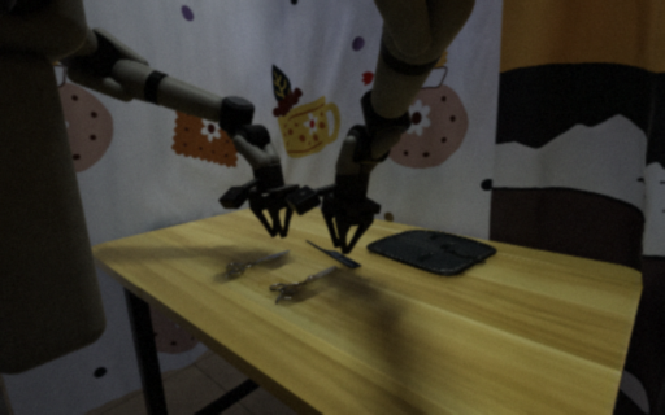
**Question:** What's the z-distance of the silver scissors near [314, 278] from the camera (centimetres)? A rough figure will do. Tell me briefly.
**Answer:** 65 cm from the camera.

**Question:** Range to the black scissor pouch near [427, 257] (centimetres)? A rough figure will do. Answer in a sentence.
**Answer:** It's about 72 cm away.

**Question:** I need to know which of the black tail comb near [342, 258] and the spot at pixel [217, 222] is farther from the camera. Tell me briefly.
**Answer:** the spot at pixel [217, 222]

